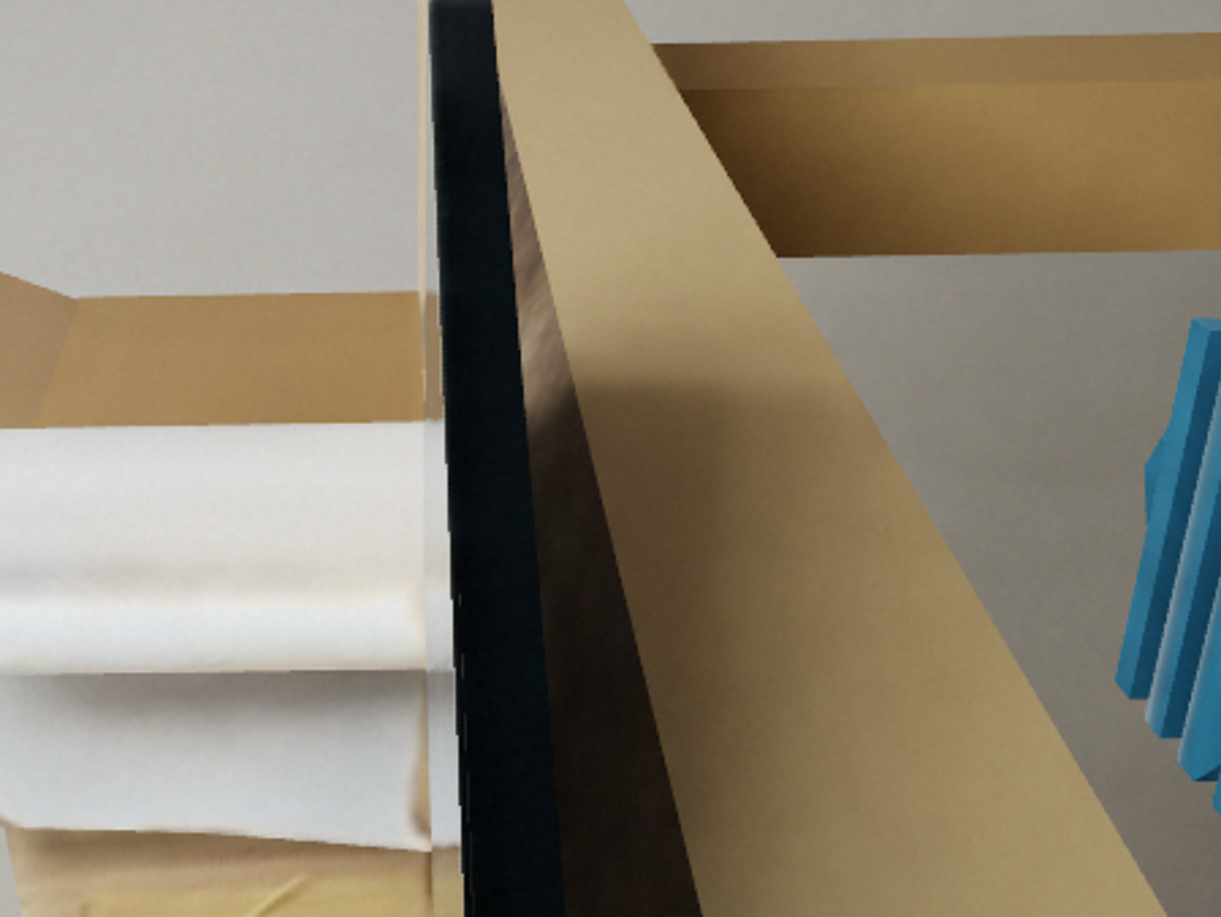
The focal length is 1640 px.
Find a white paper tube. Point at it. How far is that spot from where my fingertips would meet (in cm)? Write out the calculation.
Where the fingertips would meet: pixel (436, 503), depth ≈ 8.6 cm
White paper tube: pixel (305, 503), depth ≈ 28.7 cm
Ahead = object depth - fingertip depth = 28.7 - 8.6 = 20.1 cm
Right of the fingertips ≈ -1.6 cm
Down from the fingertips ≈ -1.4 cm
Distance = √(ahead² + right² + down²) = √(20.1² + (-1.6)² + (-1.4)²) = 20.2 cm
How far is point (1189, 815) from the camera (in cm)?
155.7
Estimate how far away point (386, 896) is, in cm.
40.6
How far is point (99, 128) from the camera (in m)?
1.199
